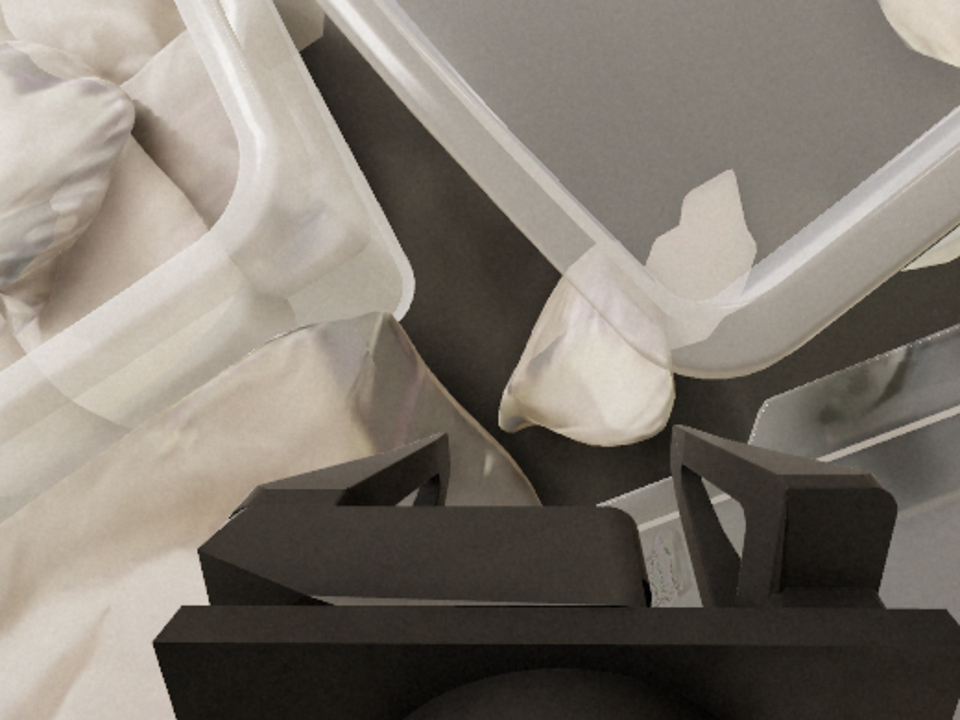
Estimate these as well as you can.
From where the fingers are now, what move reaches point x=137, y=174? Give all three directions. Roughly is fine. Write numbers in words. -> Eighteen centimetres left, eight centimetres up, ten centimetres forward
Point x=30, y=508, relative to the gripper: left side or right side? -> Left
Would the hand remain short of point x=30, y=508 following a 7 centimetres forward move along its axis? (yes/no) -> No
